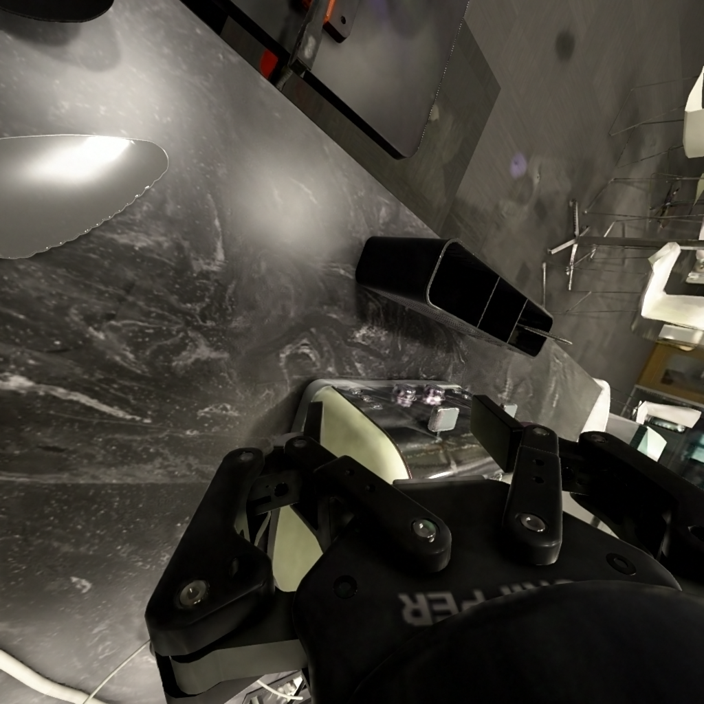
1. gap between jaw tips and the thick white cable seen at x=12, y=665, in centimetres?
Around 39.8 centimetres, I'd say.
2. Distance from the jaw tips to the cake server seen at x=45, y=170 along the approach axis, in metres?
Roughly 0.065 metres.
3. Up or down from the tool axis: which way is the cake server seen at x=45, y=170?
Go up.
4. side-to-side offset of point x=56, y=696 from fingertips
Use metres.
I'd say 0.297 metres left.
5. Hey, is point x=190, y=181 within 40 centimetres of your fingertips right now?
yes
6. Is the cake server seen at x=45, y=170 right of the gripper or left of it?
left
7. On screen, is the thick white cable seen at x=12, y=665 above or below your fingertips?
In the picture, the thick white cable seen at x=12, y=665 is below the fingertips.
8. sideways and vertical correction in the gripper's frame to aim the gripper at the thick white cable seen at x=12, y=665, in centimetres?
Move the gripper 30.8 centimetres left and 24.8 centimetres down.
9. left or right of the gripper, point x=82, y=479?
Left!
